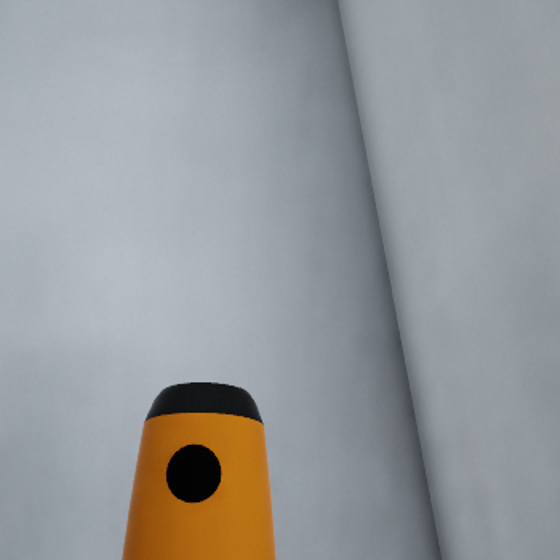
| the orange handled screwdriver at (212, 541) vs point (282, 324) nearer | the orange handled screwdriver at (212, 541) |
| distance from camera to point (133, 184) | 24.1 centimetres |
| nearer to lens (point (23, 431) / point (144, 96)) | point (23, 431) |
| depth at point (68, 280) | 21.2 centimetres |
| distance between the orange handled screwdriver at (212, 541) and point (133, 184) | 19.2 centimetres |
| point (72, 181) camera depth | 23.7 centimetres |
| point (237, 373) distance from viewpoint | 20.3 centimetres |
